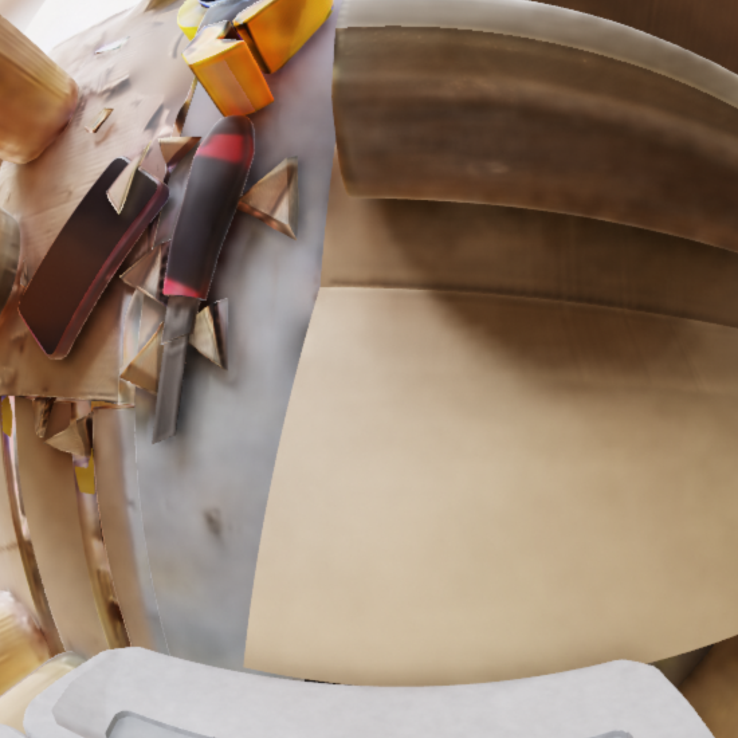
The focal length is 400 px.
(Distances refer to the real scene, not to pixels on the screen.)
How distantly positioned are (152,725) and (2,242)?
379 millimetres

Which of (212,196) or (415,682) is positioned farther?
(212,196)

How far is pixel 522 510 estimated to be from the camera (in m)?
0.143

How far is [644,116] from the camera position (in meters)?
0.112

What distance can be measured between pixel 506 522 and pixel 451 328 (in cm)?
10.5

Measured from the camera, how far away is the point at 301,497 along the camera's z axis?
15.3 cm

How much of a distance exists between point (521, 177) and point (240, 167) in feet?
0.574

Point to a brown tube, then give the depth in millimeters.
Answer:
[735, 157], 109 millimeters

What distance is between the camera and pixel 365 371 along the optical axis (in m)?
0.191

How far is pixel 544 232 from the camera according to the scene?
22.0 centimetres

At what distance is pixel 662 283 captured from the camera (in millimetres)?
212

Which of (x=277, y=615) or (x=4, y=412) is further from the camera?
(x=4, y=412)

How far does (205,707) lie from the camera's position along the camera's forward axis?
0.081m

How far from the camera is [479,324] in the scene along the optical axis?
20.7 cm

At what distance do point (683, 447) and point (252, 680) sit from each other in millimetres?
214

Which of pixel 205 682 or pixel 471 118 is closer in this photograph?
pixel 205 682

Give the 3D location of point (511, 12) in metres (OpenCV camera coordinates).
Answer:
(0.054, -0.149, 0.110)

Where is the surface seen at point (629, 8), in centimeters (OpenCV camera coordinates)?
(18.8, -28.2, 16.6)

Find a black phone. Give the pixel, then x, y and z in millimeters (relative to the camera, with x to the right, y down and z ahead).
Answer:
(98,222), at (-205, -112, 239)
